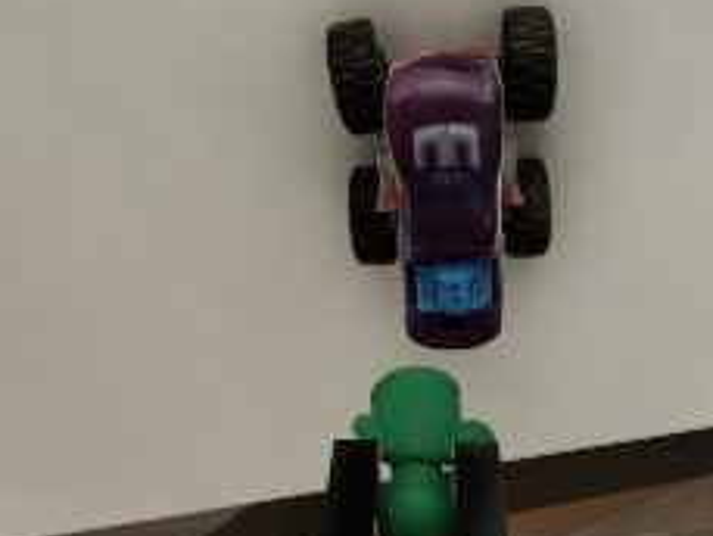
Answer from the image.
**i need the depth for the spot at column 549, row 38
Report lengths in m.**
0.193

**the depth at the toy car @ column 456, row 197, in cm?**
19.1

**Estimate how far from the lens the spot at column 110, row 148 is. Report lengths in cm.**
24.3

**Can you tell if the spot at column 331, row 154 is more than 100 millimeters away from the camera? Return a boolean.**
true

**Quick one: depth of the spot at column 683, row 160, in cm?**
23.6

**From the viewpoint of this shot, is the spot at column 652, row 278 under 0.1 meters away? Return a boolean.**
false

